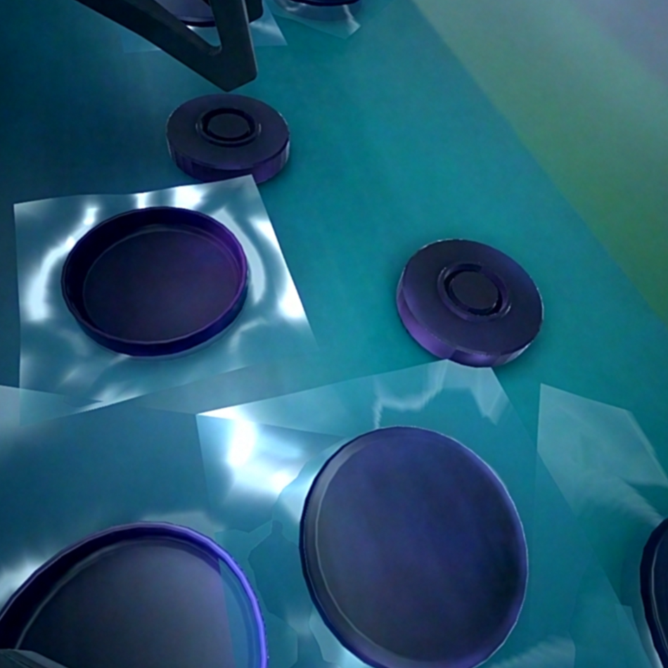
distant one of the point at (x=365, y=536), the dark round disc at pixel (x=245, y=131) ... dark round disc at pixel (x=245, y=131)
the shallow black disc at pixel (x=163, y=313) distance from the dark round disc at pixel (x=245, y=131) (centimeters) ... 9.7
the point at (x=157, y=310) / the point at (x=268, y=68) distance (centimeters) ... 17.3
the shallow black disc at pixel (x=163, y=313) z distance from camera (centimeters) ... 15.9
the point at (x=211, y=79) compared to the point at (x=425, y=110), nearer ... point at (x=211, y=79)
